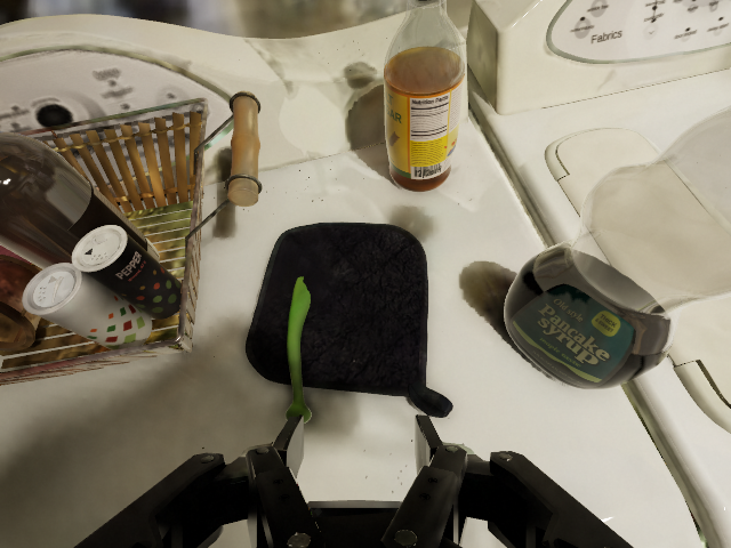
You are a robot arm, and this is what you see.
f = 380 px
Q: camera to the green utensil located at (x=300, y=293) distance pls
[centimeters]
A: roughly 33.6 centimeters
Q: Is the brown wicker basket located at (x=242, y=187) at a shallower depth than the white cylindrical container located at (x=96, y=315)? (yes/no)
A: yes
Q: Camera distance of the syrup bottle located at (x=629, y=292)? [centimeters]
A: roughly 18.6 centimeters
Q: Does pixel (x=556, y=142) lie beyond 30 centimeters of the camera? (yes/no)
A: yes
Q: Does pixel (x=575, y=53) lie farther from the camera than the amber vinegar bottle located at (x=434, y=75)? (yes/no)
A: yes
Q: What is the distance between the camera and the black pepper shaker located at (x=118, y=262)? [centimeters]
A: roughly 27.8 centimeters
